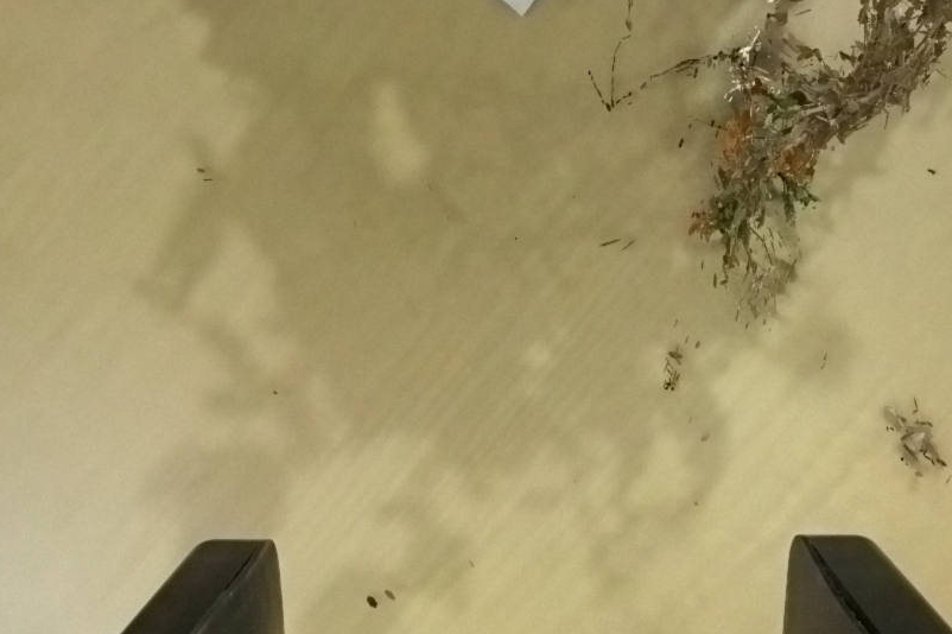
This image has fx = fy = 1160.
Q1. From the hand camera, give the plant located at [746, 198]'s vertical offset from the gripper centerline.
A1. up 3.0cm

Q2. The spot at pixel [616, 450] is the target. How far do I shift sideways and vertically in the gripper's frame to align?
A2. right 2.9cm and down 5.9cm

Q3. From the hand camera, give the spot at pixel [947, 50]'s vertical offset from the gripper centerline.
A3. up 7.7cm

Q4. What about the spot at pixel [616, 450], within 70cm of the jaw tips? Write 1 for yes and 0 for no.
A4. 1

